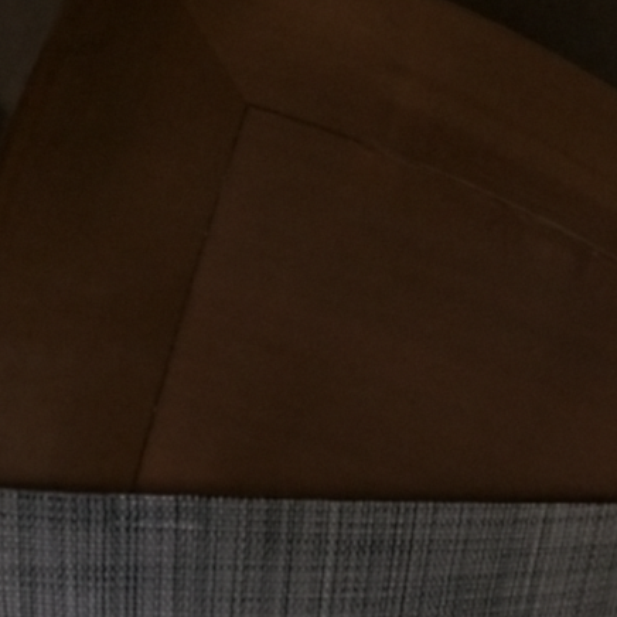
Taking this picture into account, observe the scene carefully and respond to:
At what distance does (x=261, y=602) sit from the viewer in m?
0.202

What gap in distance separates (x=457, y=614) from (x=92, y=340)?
0.571 feet

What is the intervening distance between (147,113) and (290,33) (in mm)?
63

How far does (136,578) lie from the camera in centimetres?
19.4

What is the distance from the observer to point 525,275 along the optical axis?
233 mm

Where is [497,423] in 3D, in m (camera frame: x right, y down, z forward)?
(0.073, 0.042, 0.226)

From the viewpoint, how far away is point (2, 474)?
18.8 cm

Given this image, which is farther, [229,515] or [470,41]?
[470,41]

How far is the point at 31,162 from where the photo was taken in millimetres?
199

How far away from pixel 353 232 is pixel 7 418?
5.44 inches

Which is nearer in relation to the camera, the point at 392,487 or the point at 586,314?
the point at 392,487

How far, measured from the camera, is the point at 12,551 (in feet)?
0.605

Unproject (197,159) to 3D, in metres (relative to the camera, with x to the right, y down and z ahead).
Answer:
(-0.038, -0.053, 0.210)

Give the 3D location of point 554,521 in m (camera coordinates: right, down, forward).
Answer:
(0.101, 0.081, 0.224)

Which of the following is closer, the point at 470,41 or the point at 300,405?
the point at 300,405

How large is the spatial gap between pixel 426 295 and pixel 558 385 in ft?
0.220

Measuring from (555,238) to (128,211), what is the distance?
0.164 meters

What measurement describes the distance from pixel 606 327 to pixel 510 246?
0.182ft

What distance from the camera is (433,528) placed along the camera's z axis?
215 mm

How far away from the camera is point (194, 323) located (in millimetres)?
207

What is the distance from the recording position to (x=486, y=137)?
23.2cm
